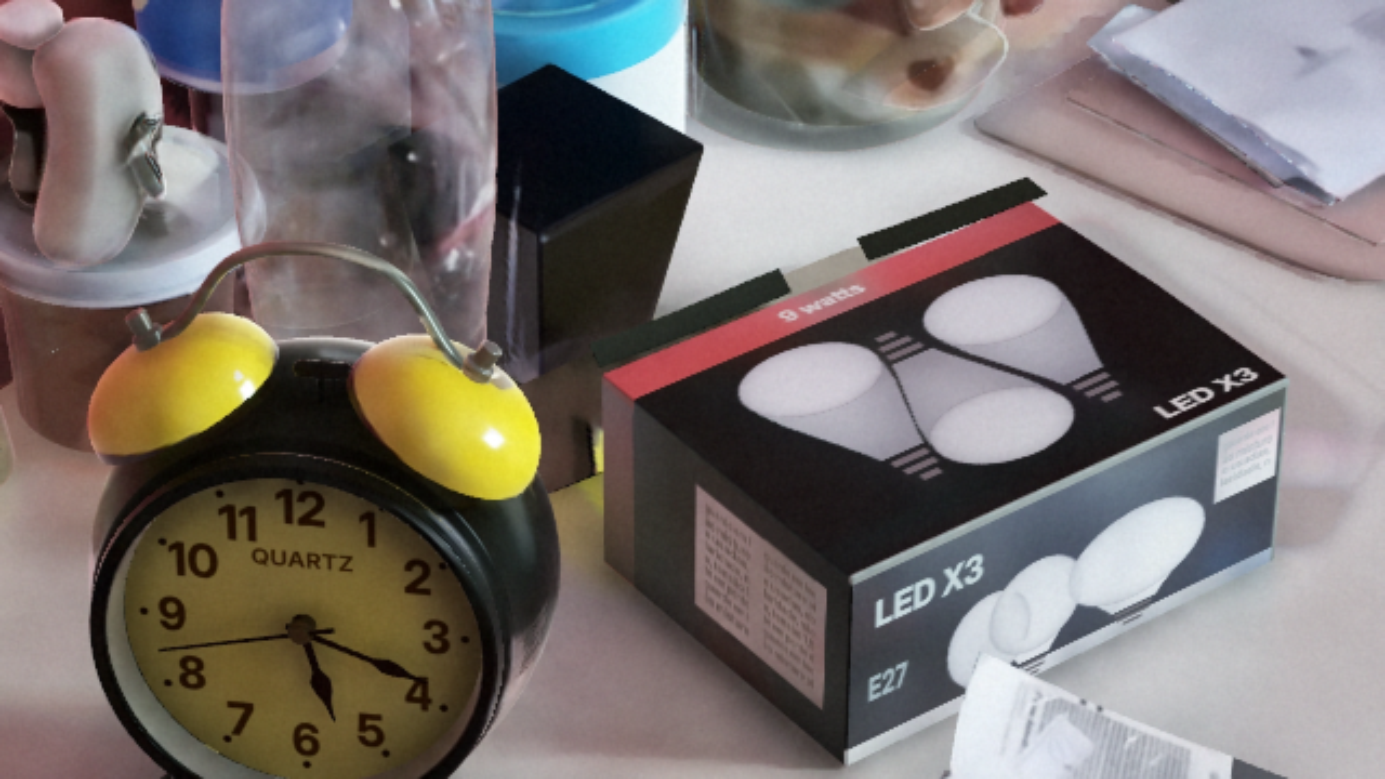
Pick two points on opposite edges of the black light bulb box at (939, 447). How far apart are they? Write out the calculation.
Actual size ≈ 17.1 cm
Edge pixels: (640, 592), (1205, 320)
Size in pixels = sqrt((1205 - 640)^2 + (592 - 320)^2) = 627 px
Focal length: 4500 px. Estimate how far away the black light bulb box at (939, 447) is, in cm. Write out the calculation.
Distance = focal length * actual size / size in pixels = 4500 * 17.1 / 627 = 122.7 cm
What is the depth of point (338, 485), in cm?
108.3
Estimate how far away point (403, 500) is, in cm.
108.5
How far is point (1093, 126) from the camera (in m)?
1.429
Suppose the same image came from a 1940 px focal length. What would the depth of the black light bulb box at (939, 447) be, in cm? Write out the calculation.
Distance = focal length * actual size / size in pixels = 1940 * 17.1 / 627 = 52.9 cm
